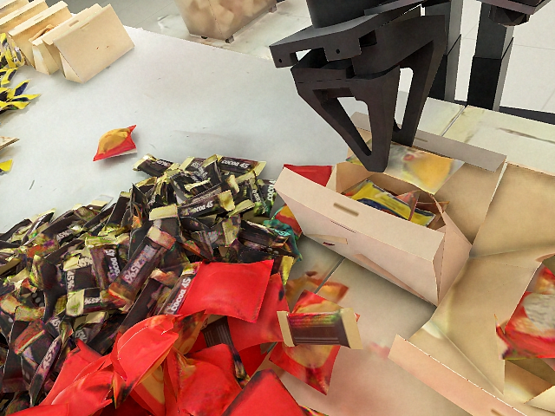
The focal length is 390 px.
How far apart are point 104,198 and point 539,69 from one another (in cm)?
172.9

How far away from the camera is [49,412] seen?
211 millimetres

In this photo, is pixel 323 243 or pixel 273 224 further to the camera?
pixel 273 224

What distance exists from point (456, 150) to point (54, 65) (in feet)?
2.537

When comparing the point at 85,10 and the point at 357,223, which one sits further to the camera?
the point at 85,10

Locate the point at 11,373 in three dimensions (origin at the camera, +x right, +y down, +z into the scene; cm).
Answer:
(-20.2, 12.5, 29.9)

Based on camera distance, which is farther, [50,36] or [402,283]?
[50,36]

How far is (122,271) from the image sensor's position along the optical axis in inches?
12.60

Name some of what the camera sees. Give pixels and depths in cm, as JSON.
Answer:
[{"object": "beige box", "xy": [96, 20], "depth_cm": 70.0}, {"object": "yellow cream packet", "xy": [427, 174], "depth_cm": 25.7}]

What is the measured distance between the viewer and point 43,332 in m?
0.309

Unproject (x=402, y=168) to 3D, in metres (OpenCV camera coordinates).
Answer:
(0.083, -0.026, 0.262)

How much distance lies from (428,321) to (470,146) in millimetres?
130

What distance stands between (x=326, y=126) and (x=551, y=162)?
0.225 m

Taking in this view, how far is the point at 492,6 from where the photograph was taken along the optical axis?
18.3 centimetres

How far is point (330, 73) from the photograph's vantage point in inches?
8.99

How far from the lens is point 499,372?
0.740ft

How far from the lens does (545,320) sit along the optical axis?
23.6 centimetres

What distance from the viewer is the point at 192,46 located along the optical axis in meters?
0.701
